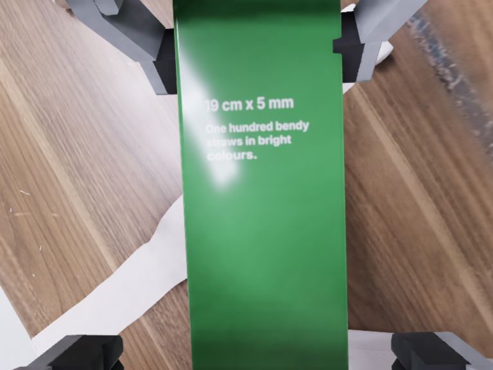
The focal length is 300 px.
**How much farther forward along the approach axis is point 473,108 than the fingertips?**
0.195 m.

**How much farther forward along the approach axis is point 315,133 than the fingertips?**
0.013 m.

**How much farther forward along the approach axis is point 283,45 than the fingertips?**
0.011 m.

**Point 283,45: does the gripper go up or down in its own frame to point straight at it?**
Up.

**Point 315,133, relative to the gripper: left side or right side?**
Right.

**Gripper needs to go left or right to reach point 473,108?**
Right.

